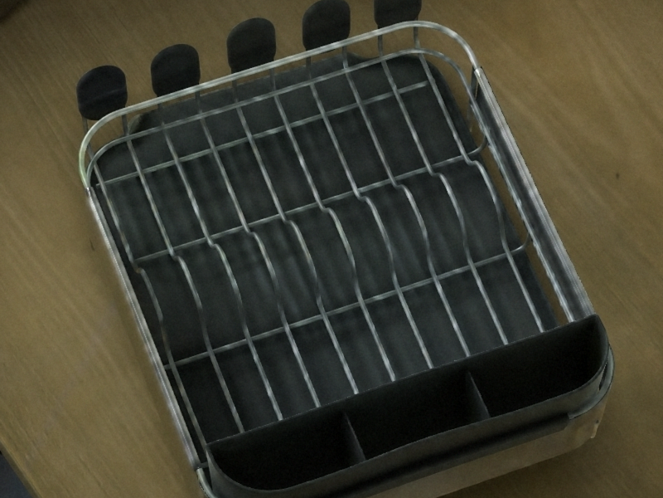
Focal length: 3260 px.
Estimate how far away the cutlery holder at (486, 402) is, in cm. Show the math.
Actual size ≈ 7.3 cm
Edge pixels: (398, 379), (430, 474)
Apparent size = √((430 - 398)² + (474 - 379)²) = 100 px
Distance = focal length · actual size / apparent size = 3260 · 7.3 / 100 = 238.0 cm
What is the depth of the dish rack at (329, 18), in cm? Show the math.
Actual size ≈ 34.1 cm
Edge pixels: (122, 322), (525, 161)
Apparent size = √((525 - 122)² + (322 - 161)²) = 434 px
Distance = focal length · actual size / apparent size = 3260 · 34.1 / 434 = 256.1 cm
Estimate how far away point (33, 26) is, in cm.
263.2
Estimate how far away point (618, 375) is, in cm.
252.1
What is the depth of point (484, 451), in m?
2.355
